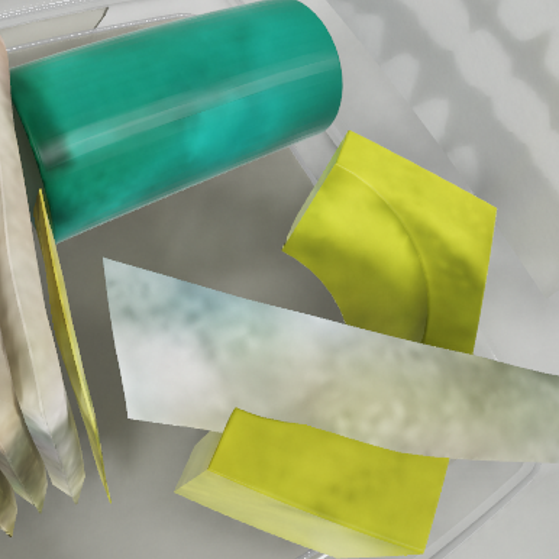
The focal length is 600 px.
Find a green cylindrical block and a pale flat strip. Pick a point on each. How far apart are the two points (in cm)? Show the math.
Green cylindrical block: at (168, 87), depth ≈ 9.1 cm
Pale flat strip: at (175, 380), depth ≈ 6.8 cm
Gap across the image ≈ 4.0 cm
Depth gap = 9.1 − 6.8 = 2.3 cm
Distance = √(gap across the image² + depth gap²) = √(4.0² + 2.3²) = 4.6 cm
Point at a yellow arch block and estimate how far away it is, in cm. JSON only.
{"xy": [394, 246], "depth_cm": 9.2}
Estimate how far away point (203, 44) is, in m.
0.096
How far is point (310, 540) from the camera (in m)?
0.080
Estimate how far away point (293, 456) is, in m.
0.066
